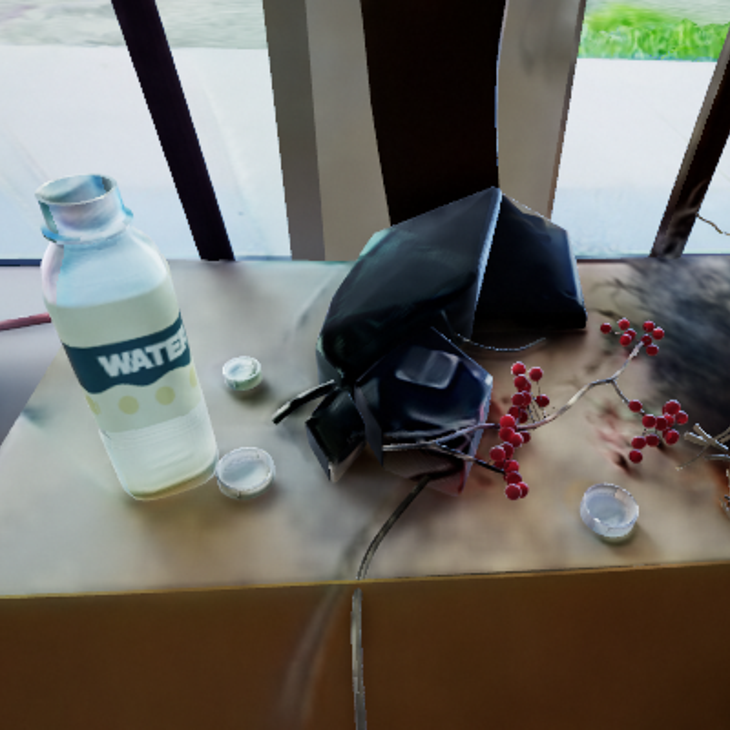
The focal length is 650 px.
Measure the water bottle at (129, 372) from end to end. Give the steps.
Actual size ~ 19.9 cm
Endpoints: (76, 173), (163, 498)
Size in the image = sqrt((163 - 76)**2 + (498 - 173)**2) = 336 px
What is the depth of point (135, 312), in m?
0.331
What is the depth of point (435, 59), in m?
0.680
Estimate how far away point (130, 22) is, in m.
0.518
